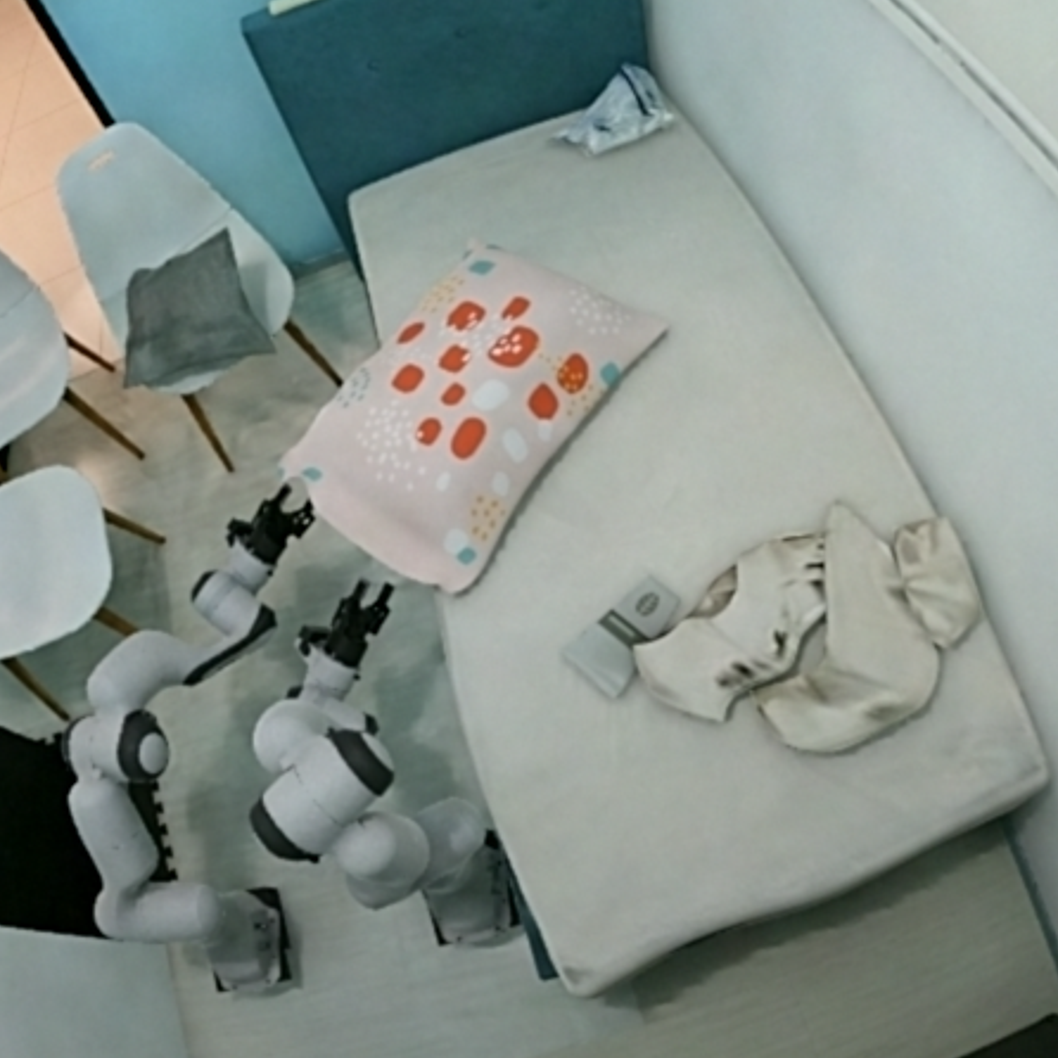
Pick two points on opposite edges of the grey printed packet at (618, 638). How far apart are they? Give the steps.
True span ≈ 20.2 cm
Opposite edges: (588, 675), (664, 586)
Apparent span = √((664 - 588)² + (675 - 586)²) = 117 px
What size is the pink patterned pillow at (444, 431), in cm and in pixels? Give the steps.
True span ≈ 65.2 cm
Opposite edges: (357, 545), (564, 275)
Apparent span = √((564 - 357)² + (545 - 275)²) = 340 px
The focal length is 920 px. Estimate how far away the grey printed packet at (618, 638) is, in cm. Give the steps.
Distance = focal length × true span / apparent span = 920 × 20.2 / 117 = 158.8 cm
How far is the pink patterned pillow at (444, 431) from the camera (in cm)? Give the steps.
Distance = focal length × true span / apparent span = 920 × 65.2 / 340 = 176.4 cm
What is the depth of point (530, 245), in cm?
201.9
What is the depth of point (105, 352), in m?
2.77
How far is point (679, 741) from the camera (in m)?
1.42
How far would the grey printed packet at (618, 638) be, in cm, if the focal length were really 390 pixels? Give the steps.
Distance = focal length × true span / apparent span = 390 × 20.2 / 117 = 67.3 cm
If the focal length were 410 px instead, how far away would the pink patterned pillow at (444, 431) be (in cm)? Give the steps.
Distance = focal length × true span / apparent span = 410 × 65.2 / 340 = 78.6 cm
